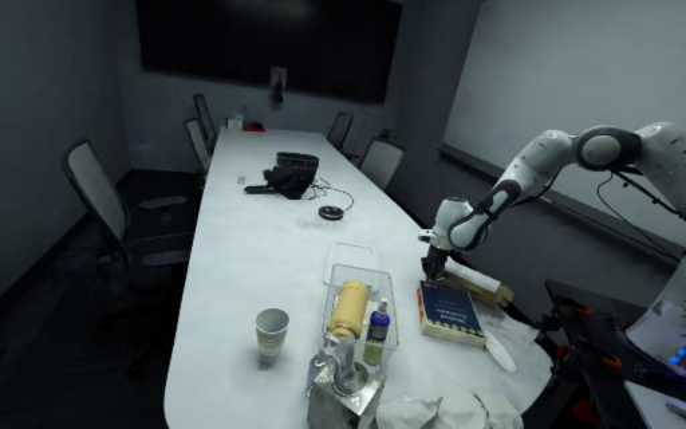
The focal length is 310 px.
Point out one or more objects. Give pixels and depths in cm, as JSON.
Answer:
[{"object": "chair", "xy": [90, 180], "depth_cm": 134.3}, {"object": "book", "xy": [450, 321], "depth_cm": 97.4}, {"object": "tissue", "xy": [346, 357], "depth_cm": 62.8}]

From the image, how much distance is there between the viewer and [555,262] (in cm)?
198.5

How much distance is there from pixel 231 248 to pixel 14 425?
1062 mm

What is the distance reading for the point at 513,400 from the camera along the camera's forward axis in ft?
2.63

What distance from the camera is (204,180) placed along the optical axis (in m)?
2.04

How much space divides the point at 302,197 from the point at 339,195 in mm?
263

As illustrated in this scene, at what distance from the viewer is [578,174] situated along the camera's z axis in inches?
72.49

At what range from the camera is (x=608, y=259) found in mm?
1694

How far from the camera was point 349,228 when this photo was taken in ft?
5.13

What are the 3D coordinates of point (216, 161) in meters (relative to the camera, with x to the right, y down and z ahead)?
(-0.902, -0.377, 2.212)

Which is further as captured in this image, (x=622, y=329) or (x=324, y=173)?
(x=324, y=173)

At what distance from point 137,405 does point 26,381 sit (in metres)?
0.50

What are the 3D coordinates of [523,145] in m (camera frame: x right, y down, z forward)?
(1.286, -0.492, 2.216)

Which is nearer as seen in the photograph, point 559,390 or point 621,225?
point 621,225

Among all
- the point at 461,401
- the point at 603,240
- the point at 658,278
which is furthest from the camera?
the point at 603,240

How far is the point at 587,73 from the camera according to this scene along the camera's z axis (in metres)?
1.81

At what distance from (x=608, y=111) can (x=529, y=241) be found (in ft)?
2.95

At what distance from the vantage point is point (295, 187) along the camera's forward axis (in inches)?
71.40
